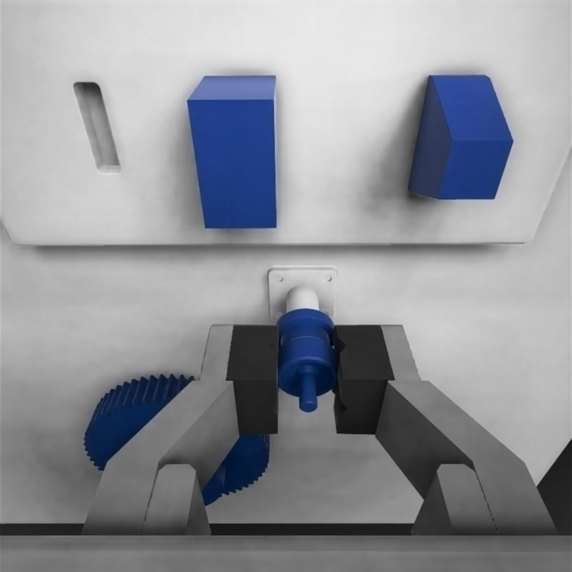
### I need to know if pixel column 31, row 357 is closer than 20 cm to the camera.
Yes.

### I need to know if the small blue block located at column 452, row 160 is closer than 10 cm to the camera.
Yes.

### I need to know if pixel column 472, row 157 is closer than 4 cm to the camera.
No.

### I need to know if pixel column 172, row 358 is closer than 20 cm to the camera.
Yes.

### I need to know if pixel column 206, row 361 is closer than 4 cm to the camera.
No.

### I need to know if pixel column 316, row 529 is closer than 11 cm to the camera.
No.

